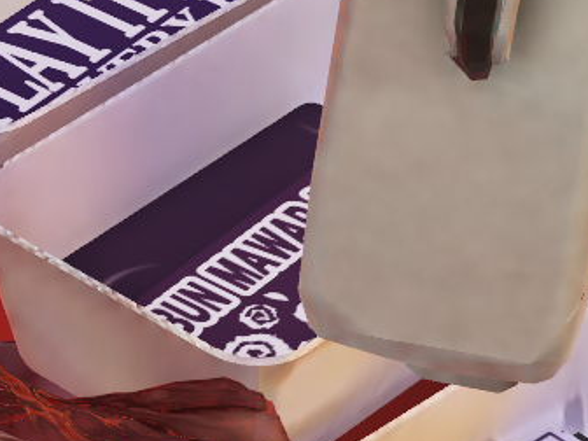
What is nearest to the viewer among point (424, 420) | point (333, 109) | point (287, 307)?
point (333, 109)

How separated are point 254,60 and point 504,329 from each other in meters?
0.436

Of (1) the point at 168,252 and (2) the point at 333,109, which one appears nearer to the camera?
(2) the point at 333,109

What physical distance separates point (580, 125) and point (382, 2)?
0.028 meters

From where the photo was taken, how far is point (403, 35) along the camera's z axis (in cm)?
55.1

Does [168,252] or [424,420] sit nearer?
[424,420]

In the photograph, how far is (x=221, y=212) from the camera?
0.977 m

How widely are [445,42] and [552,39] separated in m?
0.013

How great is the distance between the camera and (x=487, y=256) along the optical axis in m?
0.562

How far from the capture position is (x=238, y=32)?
39.06 inches

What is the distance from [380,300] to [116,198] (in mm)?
410

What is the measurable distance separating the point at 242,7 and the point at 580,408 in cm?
13.4

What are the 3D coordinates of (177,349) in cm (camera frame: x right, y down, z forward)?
(-2.3, 2.6, 90.7)

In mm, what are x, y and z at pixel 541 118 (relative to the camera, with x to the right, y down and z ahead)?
(30, -12, 552)

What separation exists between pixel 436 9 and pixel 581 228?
33 millimetres

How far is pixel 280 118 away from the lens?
1007 mm

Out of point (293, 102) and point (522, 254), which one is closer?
point (522, 254)

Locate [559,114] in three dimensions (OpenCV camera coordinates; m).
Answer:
(0.032, -0.013, 0.551)

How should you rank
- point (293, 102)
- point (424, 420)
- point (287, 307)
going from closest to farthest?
point (424, 420), point (287, 307), point (293, 102)

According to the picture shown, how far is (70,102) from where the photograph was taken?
968 mm

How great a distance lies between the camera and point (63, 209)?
962mm

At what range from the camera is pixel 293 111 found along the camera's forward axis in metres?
1.009

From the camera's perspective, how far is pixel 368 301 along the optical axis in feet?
1.864
